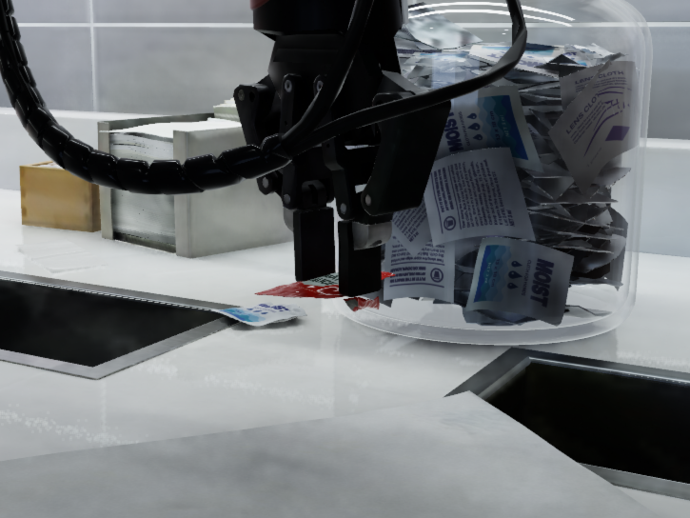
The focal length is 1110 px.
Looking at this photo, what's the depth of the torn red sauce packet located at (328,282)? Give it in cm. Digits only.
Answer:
54.8
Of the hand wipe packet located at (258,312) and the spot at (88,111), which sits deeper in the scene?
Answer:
spot at (88,111)
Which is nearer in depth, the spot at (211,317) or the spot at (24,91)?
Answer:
spot at (24,91)
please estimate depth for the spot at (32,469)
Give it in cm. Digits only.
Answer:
49.6
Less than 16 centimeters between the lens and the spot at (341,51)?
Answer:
No
